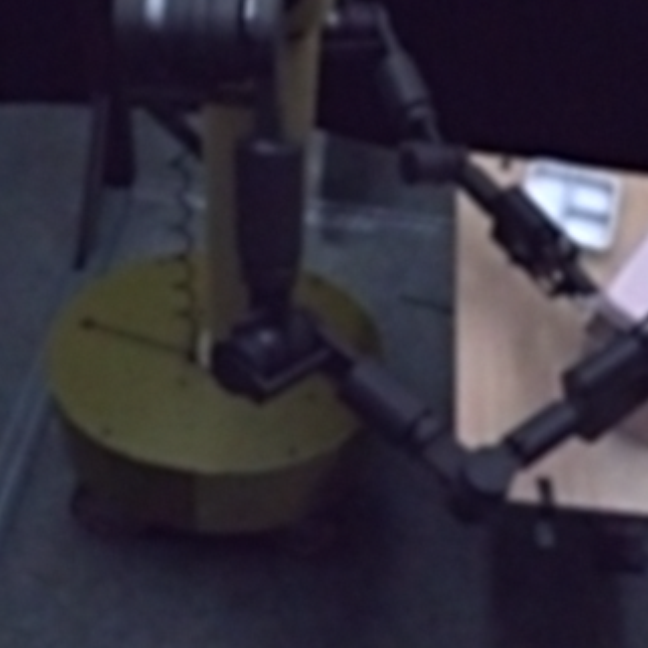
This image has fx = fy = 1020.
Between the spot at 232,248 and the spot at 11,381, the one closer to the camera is the spot at 232,248.
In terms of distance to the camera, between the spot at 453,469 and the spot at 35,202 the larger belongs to the spot at 35,202.
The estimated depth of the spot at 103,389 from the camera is 174 cm.
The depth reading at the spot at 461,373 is 143 cm.
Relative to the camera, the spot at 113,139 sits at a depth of 266 cm.
